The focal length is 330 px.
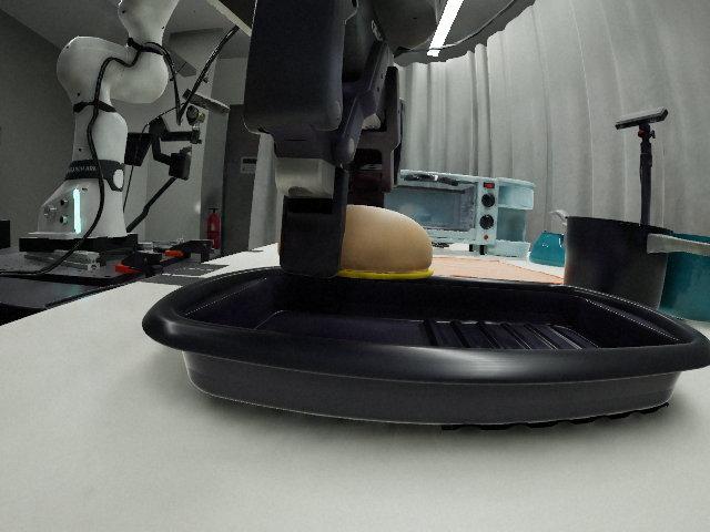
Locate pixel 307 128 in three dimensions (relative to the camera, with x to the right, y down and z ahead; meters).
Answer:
(-0.013, -0.039, 0.087)

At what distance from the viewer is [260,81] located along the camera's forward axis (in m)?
0.08

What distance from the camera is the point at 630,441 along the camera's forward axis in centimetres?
7.3

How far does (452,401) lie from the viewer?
91mm

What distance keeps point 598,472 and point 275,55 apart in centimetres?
15.1

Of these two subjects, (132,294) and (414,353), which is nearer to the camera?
(414,353)

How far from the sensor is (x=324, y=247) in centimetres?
11.0

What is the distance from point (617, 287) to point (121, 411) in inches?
12.93

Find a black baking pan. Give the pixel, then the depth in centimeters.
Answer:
(236, 319), 16.1 centimeters

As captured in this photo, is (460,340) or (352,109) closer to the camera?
(352,109)

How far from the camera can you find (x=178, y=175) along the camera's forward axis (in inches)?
31.18

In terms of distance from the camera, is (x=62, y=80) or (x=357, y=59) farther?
(x=62, y=80)

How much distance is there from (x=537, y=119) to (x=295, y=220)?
188.2 centimetres

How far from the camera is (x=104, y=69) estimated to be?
15.23 inches

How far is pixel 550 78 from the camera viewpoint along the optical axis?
4.298 ft

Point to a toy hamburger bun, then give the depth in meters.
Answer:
(382, 247), 0.114 meters

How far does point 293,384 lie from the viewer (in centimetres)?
9.5

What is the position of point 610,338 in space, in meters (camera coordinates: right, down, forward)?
(0.147, 0.042, 0.148)

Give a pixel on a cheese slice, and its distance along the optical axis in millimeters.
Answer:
(412, 275), 120 millimeters
